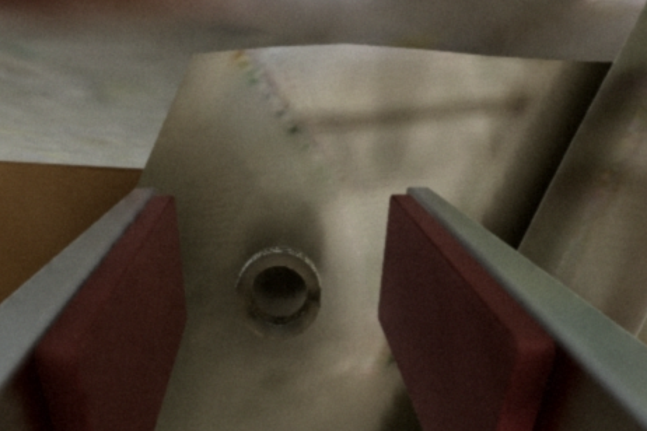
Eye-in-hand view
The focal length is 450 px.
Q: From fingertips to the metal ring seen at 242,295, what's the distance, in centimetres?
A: 1.9
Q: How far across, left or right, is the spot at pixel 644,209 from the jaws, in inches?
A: right 2.6
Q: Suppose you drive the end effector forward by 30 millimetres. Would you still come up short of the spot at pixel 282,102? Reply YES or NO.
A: YES.
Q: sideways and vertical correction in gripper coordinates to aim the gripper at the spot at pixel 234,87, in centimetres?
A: left 1.0 and up 2.4
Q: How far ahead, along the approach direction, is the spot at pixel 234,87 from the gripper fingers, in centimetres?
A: 4.2
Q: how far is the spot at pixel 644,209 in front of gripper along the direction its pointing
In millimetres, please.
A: 7
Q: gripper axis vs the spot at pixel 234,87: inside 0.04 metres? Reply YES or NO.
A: YES.
